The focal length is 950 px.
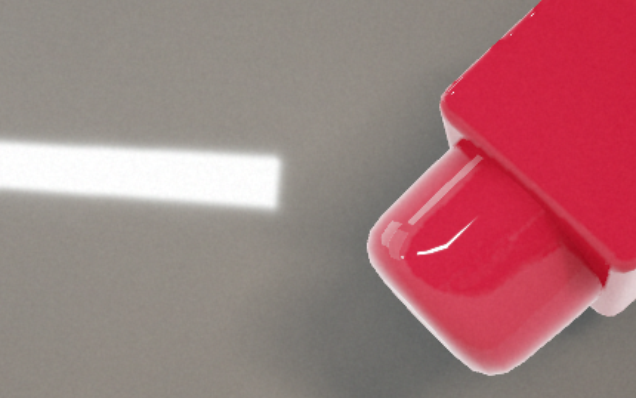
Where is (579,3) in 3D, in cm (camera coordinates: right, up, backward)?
(3.1, 2.3, -11.9)

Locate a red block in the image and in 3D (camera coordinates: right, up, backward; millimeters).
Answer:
(565, 218), at (29, -2, -113)

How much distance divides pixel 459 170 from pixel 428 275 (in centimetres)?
1.4

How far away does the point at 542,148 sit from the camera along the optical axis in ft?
0.378

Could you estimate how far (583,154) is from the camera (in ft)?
0.373

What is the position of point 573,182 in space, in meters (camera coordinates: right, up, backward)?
(0.030, 0.002, -0.113)

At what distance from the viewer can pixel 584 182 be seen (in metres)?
0.113

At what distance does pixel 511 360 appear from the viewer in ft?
0.395

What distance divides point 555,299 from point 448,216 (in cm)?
1.6

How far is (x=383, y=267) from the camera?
0.122m

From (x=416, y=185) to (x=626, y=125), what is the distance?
0.027 m

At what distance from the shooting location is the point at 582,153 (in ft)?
0.374

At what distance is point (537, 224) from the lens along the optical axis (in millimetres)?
115

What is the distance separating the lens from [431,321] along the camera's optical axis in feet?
0.388
